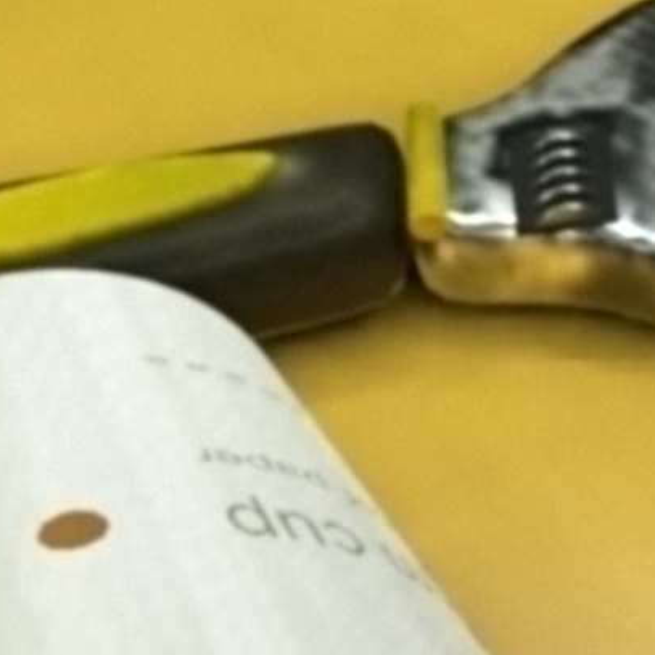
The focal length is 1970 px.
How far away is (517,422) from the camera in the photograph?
0.242m

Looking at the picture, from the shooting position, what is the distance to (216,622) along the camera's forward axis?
0.456 feet

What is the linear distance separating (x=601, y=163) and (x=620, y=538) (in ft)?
0.167

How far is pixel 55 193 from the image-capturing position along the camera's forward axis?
0.248 m

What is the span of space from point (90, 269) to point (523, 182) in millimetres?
56

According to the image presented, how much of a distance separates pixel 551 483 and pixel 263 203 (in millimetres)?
50

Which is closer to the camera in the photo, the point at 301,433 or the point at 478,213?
the point at 301,433

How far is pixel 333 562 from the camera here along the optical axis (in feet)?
0.497

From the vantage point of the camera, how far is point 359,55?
296mm

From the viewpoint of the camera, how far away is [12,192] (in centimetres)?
24.9

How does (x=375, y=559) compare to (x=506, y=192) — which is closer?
(x=375, y=559)

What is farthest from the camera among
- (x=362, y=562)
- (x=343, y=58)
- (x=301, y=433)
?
(x=343, y=58)

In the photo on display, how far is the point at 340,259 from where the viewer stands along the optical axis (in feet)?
0.799

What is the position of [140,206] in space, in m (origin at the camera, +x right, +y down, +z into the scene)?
(-0.023, -0.015, 0.244)

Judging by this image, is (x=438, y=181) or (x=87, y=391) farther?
(x=438, y=181)

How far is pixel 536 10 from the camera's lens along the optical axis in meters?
0.300

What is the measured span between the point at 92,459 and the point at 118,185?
0.311 ft

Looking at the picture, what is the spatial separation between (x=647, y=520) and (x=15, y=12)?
0.460 feet

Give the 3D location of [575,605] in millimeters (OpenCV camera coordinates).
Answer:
(28, 31, 222)

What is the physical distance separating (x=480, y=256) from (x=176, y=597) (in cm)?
11.4

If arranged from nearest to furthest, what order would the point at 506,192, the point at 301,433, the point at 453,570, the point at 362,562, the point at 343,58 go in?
the point at 362,562 < the point at 301,433 < the point at 453,570 < the point at 506,192 < the point at 343,58

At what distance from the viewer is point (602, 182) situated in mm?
248

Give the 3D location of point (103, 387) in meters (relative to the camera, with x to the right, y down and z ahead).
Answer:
(-0.019, 0.005, 0.167)
